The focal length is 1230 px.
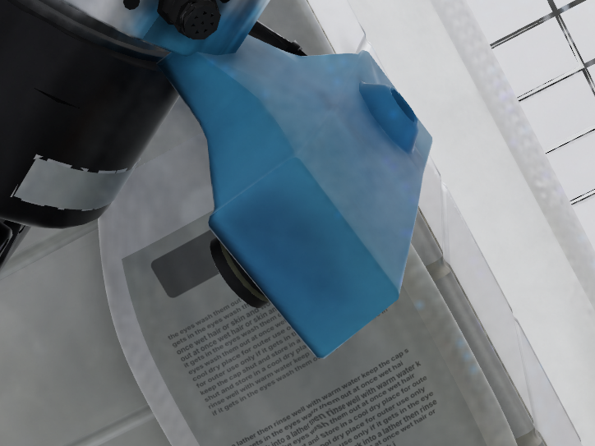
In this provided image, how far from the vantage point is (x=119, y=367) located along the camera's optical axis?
18.39 inches

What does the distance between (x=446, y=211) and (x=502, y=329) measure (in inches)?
2.20

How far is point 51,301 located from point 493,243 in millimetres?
318

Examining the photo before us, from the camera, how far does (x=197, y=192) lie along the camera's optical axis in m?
0.392

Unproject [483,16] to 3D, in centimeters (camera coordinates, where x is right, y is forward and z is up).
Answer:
(22.6, 149.2, 25.0)

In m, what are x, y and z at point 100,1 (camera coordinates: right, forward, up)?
(-0.040, 0.250, 0.045)

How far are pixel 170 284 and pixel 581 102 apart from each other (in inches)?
46.66

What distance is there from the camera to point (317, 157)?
0.807 feet

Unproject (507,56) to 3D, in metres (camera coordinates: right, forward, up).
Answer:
(0.256, 1.501, 0.203)

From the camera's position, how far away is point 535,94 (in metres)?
1.509

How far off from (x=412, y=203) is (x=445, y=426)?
14.0cm

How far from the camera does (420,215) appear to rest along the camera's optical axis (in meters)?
0.440

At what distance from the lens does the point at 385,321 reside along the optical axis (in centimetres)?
40.5

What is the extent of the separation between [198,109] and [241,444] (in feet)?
0.561

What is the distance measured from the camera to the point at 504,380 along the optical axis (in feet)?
1.481

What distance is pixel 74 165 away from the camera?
0.911ft

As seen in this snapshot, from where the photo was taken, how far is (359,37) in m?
0.527

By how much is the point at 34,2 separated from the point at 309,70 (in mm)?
79
